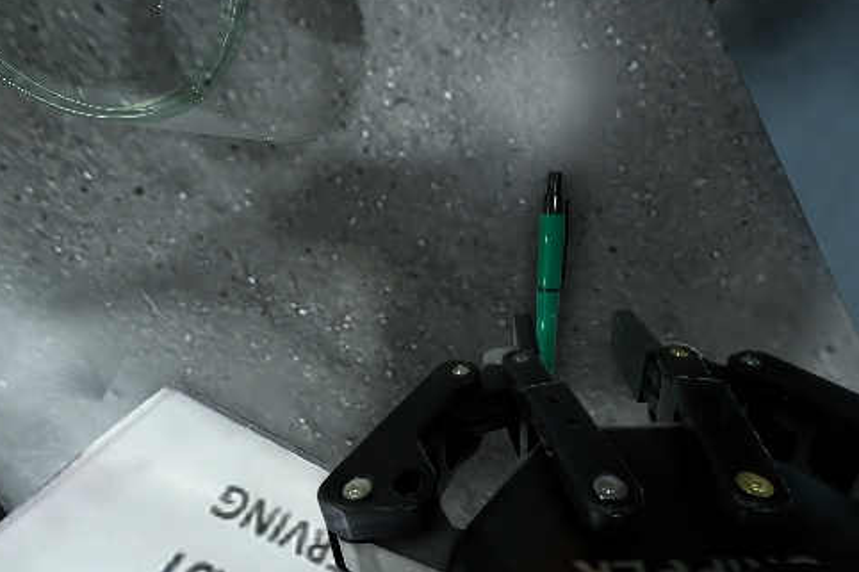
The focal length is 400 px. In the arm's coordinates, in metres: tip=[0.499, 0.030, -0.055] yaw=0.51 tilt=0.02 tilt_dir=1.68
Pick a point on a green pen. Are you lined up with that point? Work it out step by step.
Green pen: at (553, 221)
Where the gripper would land: (556, 302)
Offset right in the image ≈ -0.003 m
Offset up in the image ≈ 0.040 m
Image right, in the arm's axes = (cos(yaw), sin(yaw)) = (cos(0.51), sin(0.51)) = (0.873, 0.488)
Image up, in the arm's axes = (-sin(yaw), cos(yaw)) = (-0.488, 0.873)
Move = offset right × image right + offset up × image up = -0.003 × (0.873, 0.488) + 0.040 × (-0.488, 0.873) = (-0.022, 0.033) m
New position = tip + move = (0.499, 0.030) + (-0.022, 0.033) = (0.477, 0.063) m
Distance to move = √((-0.022)² + 0.033²) = 0.040 m
Lined up (within 0.02 m)? 0.040 ≥ 0.02, so no
